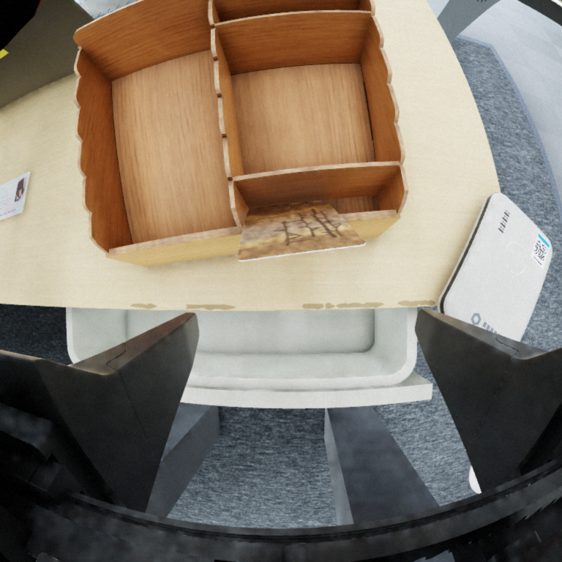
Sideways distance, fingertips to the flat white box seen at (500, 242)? 6.5 in right or so.
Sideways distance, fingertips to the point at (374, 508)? 5.2 in right or so.
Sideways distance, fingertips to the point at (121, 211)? 5.1 in left or so.
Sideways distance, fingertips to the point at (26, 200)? 12.4 in left or so.
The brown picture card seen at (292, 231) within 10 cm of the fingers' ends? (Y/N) Y
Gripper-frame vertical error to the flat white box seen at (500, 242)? It's 0.7 in up in the gripper's frame.
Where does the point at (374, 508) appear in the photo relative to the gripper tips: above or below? The point at (374, 508) appears below the gripper tips in the photo.
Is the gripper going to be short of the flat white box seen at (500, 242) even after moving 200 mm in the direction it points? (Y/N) N
